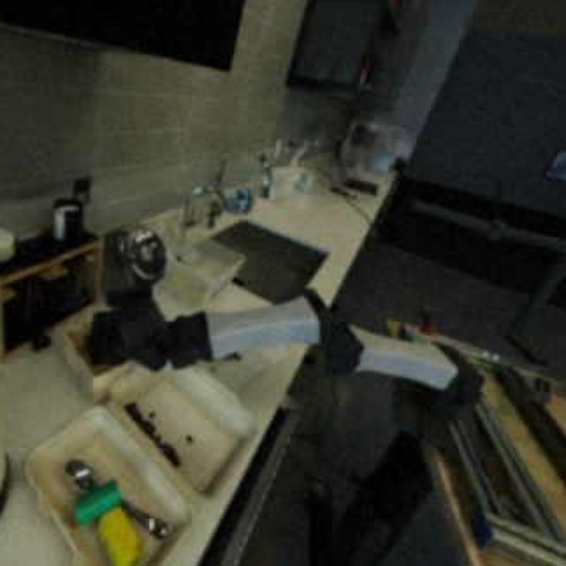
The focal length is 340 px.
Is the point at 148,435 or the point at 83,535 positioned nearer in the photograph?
the point at 83,535

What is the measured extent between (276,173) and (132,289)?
1369 mm

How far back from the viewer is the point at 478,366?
1.13 metres

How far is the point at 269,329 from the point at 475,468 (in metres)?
0.43

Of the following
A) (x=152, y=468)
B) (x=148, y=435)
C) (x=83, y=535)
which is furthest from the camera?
(x=148, y=435)

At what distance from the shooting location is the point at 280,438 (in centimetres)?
78.8

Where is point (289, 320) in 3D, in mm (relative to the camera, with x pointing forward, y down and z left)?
(608, 46, 14)

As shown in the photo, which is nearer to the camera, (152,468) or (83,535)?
(83,535)

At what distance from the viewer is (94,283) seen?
29.31 inches

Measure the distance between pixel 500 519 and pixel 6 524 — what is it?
716 millimetres

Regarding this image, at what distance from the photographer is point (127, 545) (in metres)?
0.46

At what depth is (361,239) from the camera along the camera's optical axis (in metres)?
1.76

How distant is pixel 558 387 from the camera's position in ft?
3.75

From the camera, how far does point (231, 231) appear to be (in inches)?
59.62

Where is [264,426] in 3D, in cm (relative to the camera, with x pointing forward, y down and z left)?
(73.1, 25.0, 6.8)

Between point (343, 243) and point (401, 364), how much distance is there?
0.98 meters

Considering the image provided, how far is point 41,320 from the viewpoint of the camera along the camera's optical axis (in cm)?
65.8
